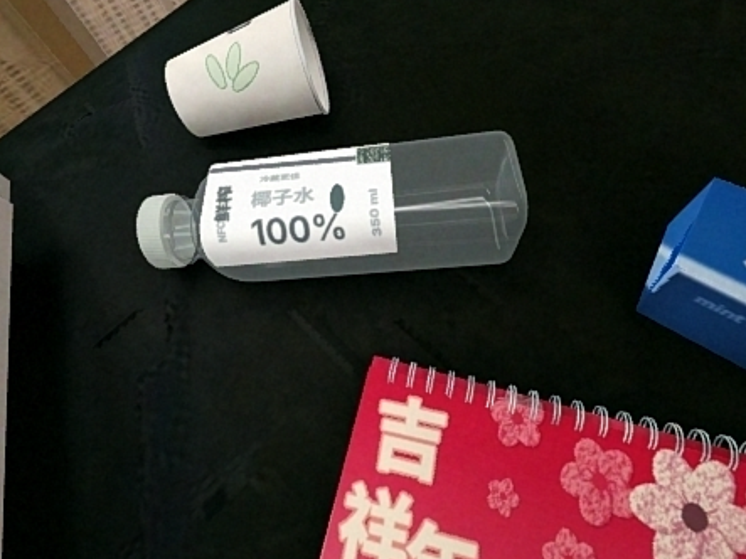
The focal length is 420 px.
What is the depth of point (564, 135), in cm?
24.2
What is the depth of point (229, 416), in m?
0.20
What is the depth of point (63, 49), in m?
0.71
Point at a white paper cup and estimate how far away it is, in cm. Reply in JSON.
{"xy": [278, 47], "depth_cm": 23.3}
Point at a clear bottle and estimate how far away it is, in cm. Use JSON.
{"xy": [239, 209], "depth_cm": 19.4}
